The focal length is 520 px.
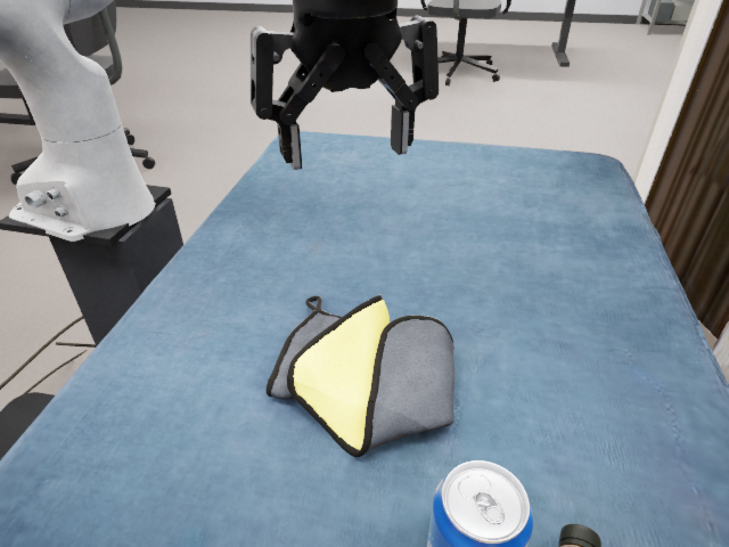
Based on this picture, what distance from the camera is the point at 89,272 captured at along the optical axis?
0.86 meters

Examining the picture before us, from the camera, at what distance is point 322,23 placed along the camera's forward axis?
36.3 centimetres

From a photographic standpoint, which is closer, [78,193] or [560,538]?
[560,538]

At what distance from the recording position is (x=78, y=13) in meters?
0.69

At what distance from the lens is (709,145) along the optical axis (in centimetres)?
125.5

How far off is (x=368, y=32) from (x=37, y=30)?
1.576 feet

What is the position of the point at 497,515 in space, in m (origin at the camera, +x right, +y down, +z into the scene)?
(0.085, 0.154, 0.332)

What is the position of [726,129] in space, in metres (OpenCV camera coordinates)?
(0.835, -0.333, 1.200)

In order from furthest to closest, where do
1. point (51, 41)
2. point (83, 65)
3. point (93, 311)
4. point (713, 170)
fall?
point (713, 170)
point (93, 311)
point (83, 65)
point (51, 41)

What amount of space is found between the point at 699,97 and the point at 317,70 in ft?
4.17

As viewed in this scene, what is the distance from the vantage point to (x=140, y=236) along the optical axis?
83.2 centimetres

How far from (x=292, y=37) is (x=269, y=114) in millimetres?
56

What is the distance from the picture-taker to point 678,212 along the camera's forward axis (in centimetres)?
137.5

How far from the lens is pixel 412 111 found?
1.406ft

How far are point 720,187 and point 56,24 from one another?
4.460 ft

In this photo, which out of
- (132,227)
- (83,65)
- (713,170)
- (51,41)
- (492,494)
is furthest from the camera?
(713,170)

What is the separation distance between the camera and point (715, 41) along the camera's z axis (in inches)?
47.76

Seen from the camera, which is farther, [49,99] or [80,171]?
[80,171]

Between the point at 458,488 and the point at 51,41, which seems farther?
the point at 51,41

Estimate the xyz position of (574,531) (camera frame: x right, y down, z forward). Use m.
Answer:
(0.157, 0.192, 0.388)

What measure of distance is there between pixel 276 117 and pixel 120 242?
0.51 m

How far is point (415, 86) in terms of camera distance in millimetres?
426
